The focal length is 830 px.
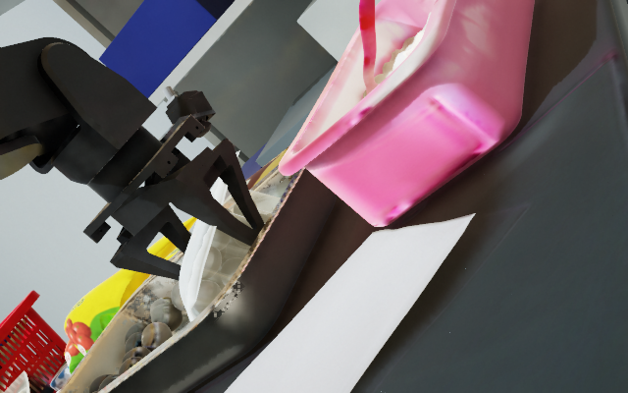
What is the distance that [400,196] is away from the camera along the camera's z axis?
48.0 cm

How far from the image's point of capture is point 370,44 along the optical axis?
1.609ft

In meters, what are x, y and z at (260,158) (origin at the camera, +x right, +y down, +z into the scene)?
(-0.121, -0.086, 1.878)

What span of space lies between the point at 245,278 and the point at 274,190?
177 mm

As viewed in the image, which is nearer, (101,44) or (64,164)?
(64,164)

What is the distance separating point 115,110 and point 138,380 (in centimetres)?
18.6

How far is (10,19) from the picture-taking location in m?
2.297

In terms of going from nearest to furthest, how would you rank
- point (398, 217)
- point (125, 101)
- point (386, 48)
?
point (398, 217), point (125, 101), point (386, 48)

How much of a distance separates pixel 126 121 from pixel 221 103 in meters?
1.731

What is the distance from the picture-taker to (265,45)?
2.142 meters

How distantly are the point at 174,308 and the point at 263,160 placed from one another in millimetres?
1141

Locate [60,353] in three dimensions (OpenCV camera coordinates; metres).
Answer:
(-0.341, 0.211, 1.113)

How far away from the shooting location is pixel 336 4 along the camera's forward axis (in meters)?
1.687

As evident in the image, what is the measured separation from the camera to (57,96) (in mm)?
538

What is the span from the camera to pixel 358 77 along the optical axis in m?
0.612

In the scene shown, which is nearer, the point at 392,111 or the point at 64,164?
the point at 392,111

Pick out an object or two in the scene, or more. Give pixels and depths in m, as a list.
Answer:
- flat rectangular sheet (333, 346): 0.400 m
- thin red strip (371, 57): 0.499 m
- red basket (50, 333): 1.118 m

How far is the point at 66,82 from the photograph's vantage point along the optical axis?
0.538 meters
